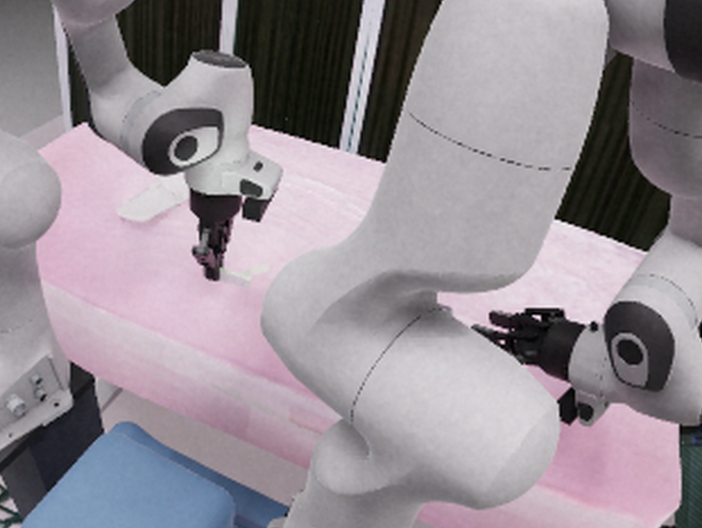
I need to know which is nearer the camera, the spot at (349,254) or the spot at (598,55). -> spot at (598,55)
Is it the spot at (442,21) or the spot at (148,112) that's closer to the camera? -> spot at (442,21)
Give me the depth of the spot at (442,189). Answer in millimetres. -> 338
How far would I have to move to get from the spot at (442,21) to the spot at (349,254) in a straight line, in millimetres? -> 161
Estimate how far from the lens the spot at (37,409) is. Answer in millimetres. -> 745
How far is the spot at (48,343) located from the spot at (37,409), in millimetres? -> 96
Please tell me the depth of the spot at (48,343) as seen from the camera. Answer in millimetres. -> 735
